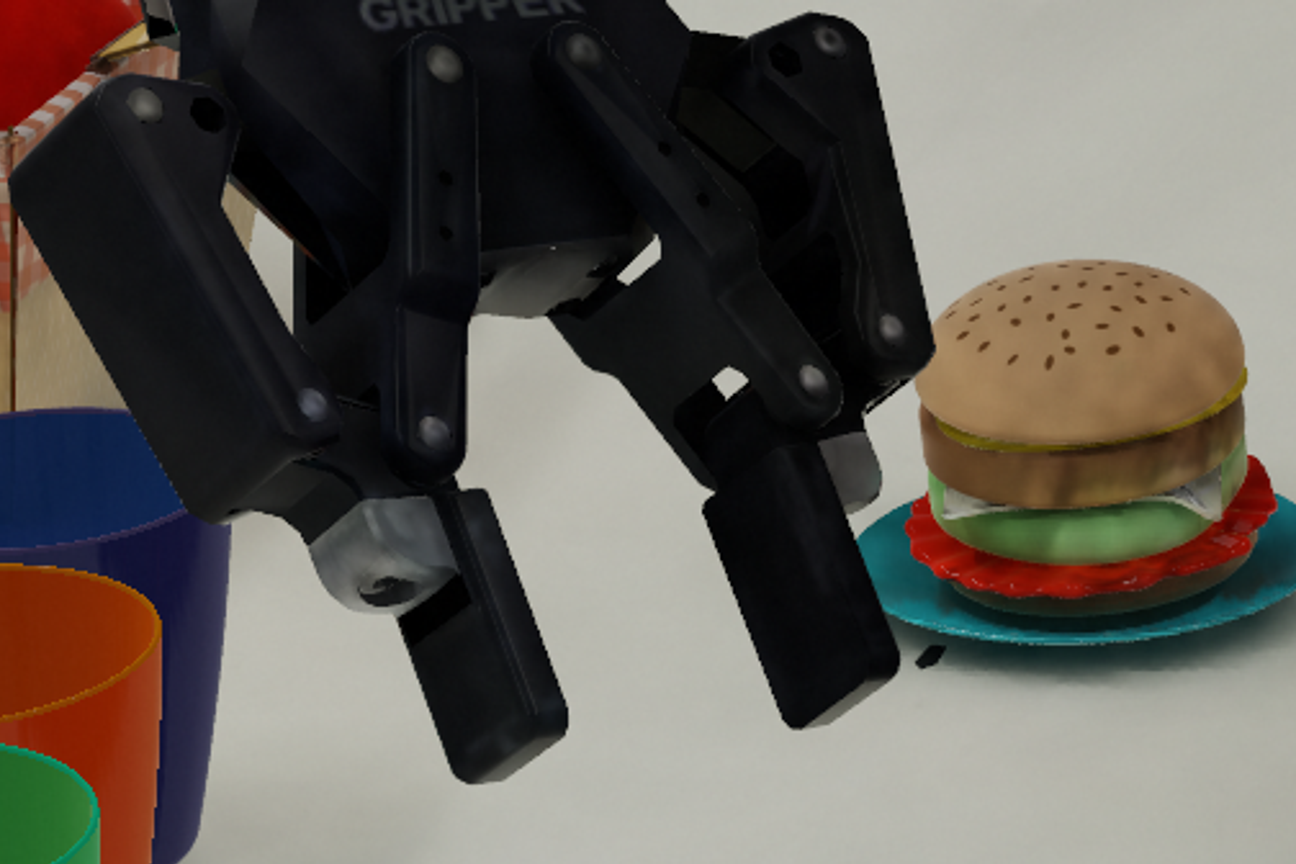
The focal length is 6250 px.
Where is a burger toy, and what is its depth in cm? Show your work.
Position in the image: (1096, 363)
Edges: (1091, 260), (1091, 614)
Size in pixels = 614 − 260 = 354 px
Physical size ≈ 7.3 cm
Distance = focal length × physical size / size in pixels = 6250 × 7.3 / 354 = 128.9 cm
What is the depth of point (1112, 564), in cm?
127.2
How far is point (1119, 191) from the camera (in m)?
1.54
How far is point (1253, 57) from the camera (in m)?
1.63
